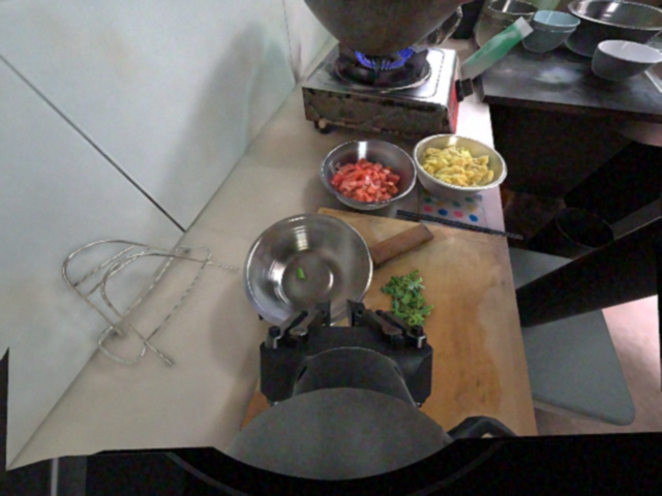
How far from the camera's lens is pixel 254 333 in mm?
325

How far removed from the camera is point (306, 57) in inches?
29.12

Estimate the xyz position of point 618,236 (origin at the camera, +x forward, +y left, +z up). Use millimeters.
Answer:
(1129, -1476, 61)

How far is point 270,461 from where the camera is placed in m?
0.04

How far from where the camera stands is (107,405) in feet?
0.93

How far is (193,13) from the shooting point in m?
0.34

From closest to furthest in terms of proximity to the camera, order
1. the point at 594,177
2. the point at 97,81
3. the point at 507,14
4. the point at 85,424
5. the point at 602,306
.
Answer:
the point at 97,81 → the point at 85,424 → the point at 602,306 → the point at 507,14 → the point at 594,177

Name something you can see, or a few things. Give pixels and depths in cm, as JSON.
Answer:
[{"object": "wire rack", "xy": [102, 285], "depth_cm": 22.5}, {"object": "gas stove", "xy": [403, 89], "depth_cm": 46.5}]

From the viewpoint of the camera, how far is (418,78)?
49.3cm

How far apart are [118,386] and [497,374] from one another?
48.7 cm

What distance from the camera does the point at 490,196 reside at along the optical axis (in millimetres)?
448

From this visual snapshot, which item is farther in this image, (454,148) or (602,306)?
(602,306)

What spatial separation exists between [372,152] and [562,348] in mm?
911

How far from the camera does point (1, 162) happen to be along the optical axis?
0.20m

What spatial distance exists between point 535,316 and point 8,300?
1103 mm

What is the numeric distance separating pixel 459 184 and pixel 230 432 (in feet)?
1.66

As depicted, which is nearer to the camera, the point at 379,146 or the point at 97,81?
the point at 97,81

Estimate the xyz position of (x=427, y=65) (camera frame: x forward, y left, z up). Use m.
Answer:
(0.515, -0.227, 0.428)
